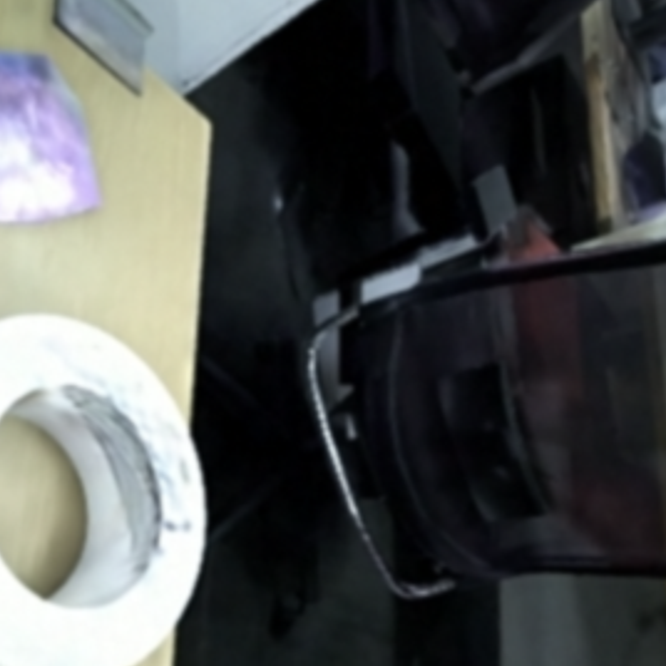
What's the depth to point 374,371? Roughly is fine.

~48 inches

Which is the more faraway one, point 38,326 or point 518,480?

point 518,480

Quick one: point 528,277 or point 180,304, which is farther out from the camera?

point 528,277

Depth-wise, which is further back, point 371,408 or point 55,152?

point 371,408

Point 55,152 to point 528,277, how far? Roughly is fine.

~34 inches

